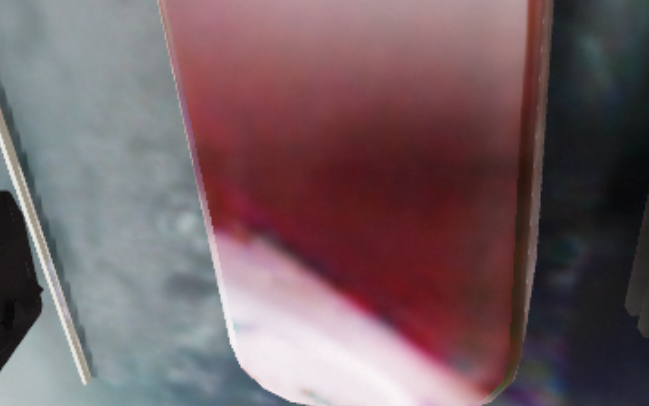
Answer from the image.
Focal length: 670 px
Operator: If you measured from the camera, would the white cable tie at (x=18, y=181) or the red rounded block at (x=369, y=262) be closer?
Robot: The red rounded block.
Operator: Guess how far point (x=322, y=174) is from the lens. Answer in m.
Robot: 0.088 m.
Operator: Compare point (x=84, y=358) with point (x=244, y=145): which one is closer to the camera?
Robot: Point (x=244, y=145).
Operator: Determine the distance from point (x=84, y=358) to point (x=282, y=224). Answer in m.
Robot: 0.094 m.
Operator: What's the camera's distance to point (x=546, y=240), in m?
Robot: 0.120 m.
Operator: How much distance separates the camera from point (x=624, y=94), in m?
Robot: 0.104 m.
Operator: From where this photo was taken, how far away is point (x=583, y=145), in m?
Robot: 0.110 m.
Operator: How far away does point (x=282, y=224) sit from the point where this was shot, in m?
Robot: 0.094 m.
